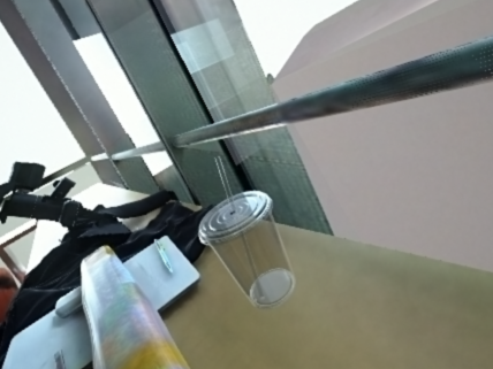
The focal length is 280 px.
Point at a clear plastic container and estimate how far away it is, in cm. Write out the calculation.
Pixel: (217, 224)
Opposite edges: (199, 235), (271, 199)
Apparent size = √((271 − 199)² + (235 − 199)²) = 80 px
Actual size ≈ 9.2 cm
Distance from the camera = focal length × actual size ÷ apparent size = 280 × 9.2 ÷ 80 = 32.2 cm
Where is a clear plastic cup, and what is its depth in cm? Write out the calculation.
Pixel: (273, 271)
Opposite edges: (236, 281), (286, 252)
Apparent size = √((286 − 236)² + (281 − 252)²) = 58 px
Actual size ≈ 6.7 cm
Distance from the camera = focal length × actual size ÷ apparent size = 280 × 6.7 ÷ 58 = 32.3 cm
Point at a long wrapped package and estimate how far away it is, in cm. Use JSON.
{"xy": [142, 338], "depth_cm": 26.6}
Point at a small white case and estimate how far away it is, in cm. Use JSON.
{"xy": [61, 309], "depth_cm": 46.6}
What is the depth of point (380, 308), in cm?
27.2
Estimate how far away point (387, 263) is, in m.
0.315
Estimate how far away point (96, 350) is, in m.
0.283
